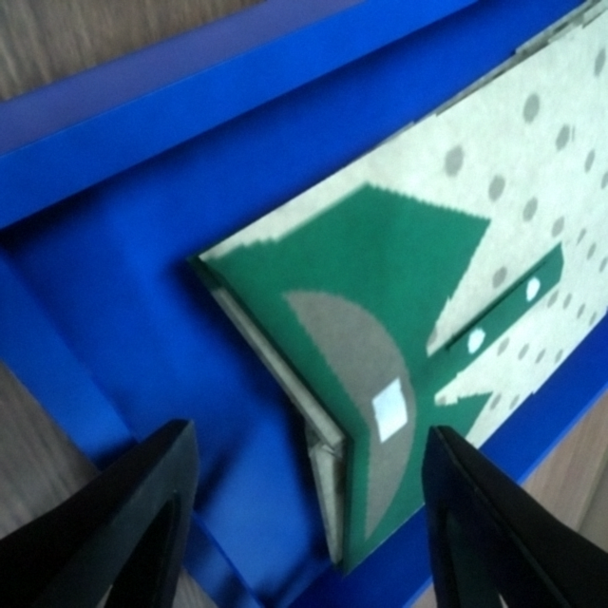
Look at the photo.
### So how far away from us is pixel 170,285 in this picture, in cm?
About 12.3 centimeters from the camera.

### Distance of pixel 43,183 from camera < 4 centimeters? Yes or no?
no

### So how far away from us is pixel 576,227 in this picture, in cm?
I'd say 20.2 centimeters.

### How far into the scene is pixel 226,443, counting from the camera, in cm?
Roughly 15.7 centimeters.

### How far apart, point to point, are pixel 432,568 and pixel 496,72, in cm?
Best guess: 14.9 centimeters.

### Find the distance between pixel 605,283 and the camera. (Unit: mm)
Somewhere near 262 millimeters.

